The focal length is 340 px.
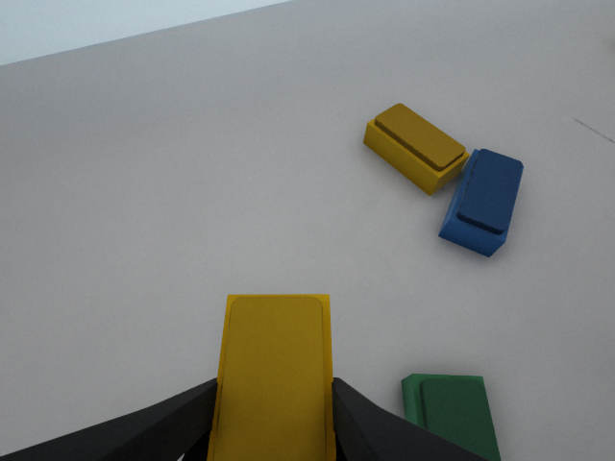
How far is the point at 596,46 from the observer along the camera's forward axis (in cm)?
32.7

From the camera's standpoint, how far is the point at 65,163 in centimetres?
23.7

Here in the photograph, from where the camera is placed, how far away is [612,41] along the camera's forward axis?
332mm

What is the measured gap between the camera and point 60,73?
0.947 feet

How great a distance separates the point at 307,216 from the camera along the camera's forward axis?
0.218m

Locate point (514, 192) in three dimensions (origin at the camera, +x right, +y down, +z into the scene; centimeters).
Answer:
(12.1, -2.2, 20.1)

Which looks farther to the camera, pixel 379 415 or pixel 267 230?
pixel 267 230

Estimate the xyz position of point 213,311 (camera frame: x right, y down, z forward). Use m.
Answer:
(-0.050, 0.044, 0.184)

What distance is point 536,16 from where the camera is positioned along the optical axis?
35.4cm

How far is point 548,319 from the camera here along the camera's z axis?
0.186m

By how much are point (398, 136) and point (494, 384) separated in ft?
0.496

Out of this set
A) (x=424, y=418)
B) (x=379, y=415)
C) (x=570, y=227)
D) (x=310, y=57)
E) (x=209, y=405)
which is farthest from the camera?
(x=310, y=57)

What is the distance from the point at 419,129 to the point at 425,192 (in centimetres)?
4.2

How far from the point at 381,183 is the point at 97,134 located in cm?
20.8

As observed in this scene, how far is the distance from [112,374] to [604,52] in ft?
1.538

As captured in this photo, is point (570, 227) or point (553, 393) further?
point (570, 227)

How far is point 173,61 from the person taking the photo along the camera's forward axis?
0.300 metres
